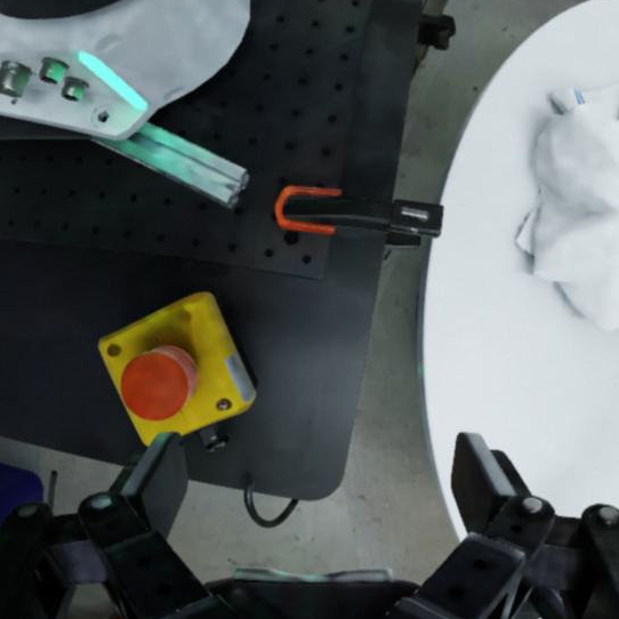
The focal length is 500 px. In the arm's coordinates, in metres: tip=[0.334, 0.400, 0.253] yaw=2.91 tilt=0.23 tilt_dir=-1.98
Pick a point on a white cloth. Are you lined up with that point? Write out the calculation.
White cloth: pixel (587, 215)
Where the gripper would land: (312, 370)
Error right in the image ~ 0.225 m
Error up in the image ~ 0.124 m
Image right, in the arm's axes = (cos(yaw), sin(yaw)) = (cos(2.91), sin(2.91)) = (-0.973, 0.230)
Image up, in the arm's axes = (-sin(yaw), cos(yaw)) = (-0.230, -0.973)
Move = error right * image right + error up * image up = 0.225 * (-0.973, 0.230) + 0.124 * (-0.230, -0.973) = (-0.247, -0.069) m
New position = tip + move = (0.334, 0.400) + (-0.247, -0.069) = (0.087, 0.331) m
Length of the move = sqrt((-0.247)**2 + (-0.069)**2) = 0.256 m
Lined up (within 0.02 m)? 0.256 >= 0.02, so no
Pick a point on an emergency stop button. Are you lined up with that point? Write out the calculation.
Emergency stop button: pixel (162, 370)
Where the gripper would land: (312, 370)
Error right in the image ~ -0.076 m
Error up in the image ~ 0.014 m
Image right, in the arm's axes = (cos(yaw), sin(yaw)) = (cos(2.91), sin(2.91)) = (-0.973, 0.230)
Image up, in the arm's axes = (-sin(yaw), cos(yaw)) = (-0.230, -0.973)
Move = error right * image right + error up * image up = -0.076 * (-0.973, 0.230) + 0.014 * (-0.230, -0.973) = (0.071, -0.031) m
New position = tip + move = (0.334, 0.400) + (0.071, -0.031) = (0.405, 0.369) m
Length of the move = sqrt(0.071**2 + (-0.031)**2) = 0.077 m
Lined up (within 0.02 m)? 0.077 >= 0.02, so no
